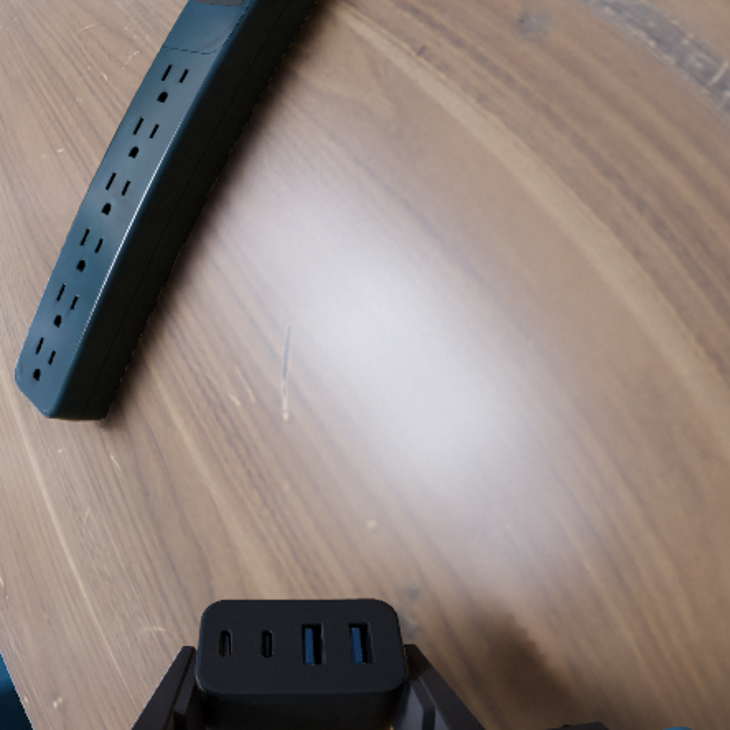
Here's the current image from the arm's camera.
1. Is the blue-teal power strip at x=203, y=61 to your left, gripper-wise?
yes
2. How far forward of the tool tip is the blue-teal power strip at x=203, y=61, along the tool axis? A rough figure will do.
7cm
